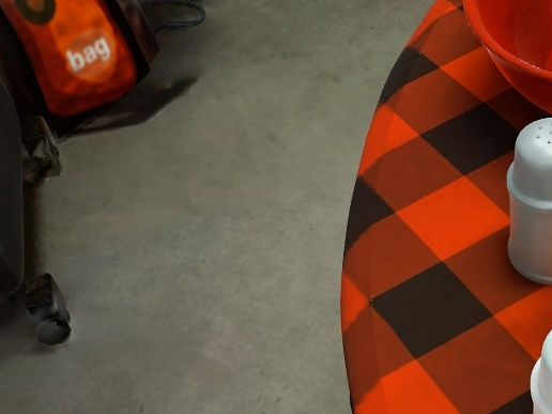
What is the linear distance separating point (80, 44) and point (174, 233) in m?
0.418

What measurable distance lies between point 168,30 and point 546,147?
1654 mm

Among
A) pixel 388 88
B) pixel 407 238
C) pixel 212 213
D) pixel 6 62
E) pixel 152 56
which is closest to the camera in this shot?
pixel 407 238

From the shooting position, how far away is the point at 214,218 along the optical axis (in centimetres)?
159.8

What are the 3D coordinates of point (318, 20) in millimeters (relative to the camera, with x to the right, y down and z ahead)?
(80, -351, 1906)

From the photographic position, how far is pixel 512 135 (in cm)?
51.3

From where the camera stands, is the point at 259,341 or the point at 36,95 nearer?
the point at 259,341

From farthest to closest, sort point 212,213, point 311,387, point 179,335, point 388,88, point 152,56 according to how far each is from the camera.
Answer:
point 152,56, point 212,213, point 179,335, point 311,387, point 388,88

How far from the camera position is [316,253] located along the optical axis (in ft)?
4.920

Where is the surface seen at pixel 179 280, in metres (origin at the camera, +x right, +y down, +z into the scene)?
(-0.145, 0.111, 1.523)

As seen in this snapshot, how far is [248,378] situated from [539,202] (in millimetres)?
996

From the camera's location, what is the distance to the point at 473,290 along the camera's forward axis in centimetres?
45.1

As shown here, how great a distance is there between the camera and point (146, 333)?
1466mm

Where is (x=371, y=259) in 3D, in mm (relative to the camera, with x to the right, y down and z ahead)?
(45, 25, 477)

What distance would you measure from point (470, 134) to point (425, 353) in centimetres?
13.8

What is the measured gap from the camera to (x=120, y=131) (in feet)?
5.921

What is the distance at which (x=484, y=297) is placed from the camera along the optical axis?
0.446m

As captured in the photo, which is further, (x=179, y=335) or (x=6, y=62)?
(x=6, y=62)

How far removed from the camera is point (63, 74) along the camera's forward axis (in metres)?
1.772

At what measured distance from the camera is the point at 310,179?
1.612 m

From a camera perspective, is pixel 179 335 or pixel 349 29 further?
pixel 349 29

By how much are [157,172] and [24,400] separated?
454 mm

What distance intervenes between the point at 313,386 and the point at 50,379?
0.384m
